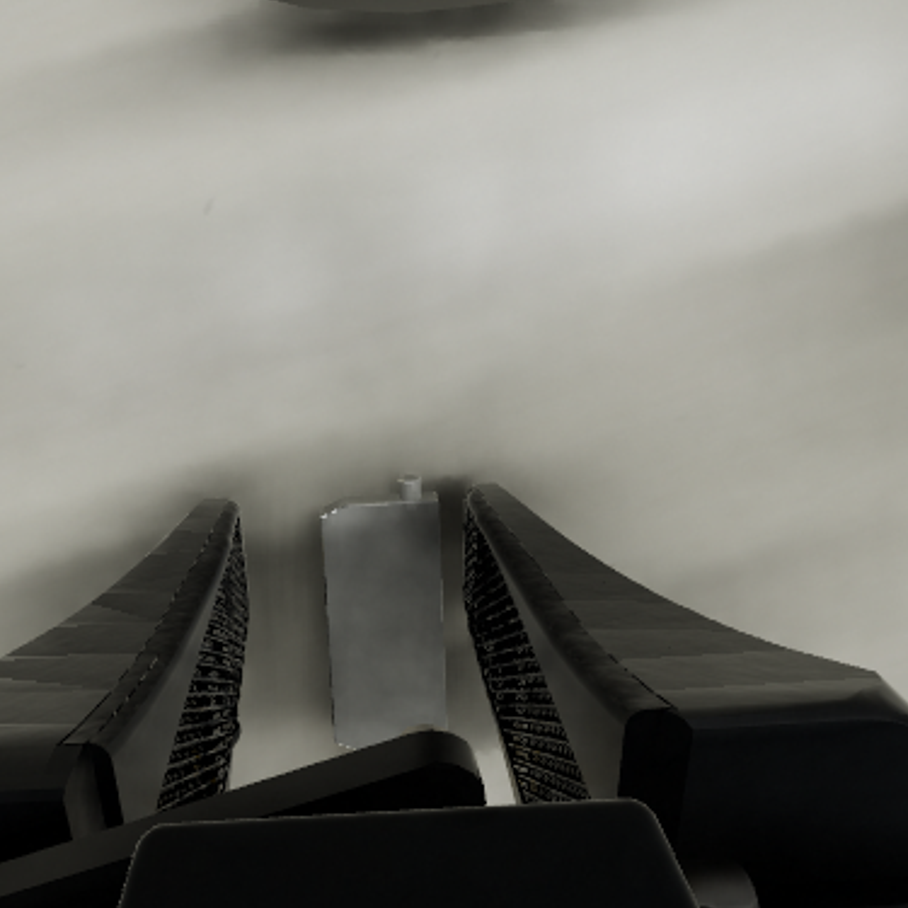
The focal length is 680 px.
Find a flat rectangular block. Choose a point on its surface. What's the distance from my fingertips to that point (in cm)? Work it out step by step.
Where the fingertips would meet: at (355, 540), depth ≈ 12.1 cm
Flat rectangular block: at (403, 691), depth ≈ 12.8 cm
Ahead = object depth − fingertip depth = 12.8 − 12.1 = 0.7 cm
Right of the fingertips ≈ 0.9 cm
Down from the fingertips ≈ 3.0 cm
Straight-line distance = √(ahead² + right² + down²) = √(0.7² + 0.9² + 3.0²) = 3.2 cm
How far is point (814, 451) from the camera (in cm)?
13.0
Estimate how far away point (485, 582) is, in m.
0.104
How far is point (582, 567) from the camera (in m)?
0.086
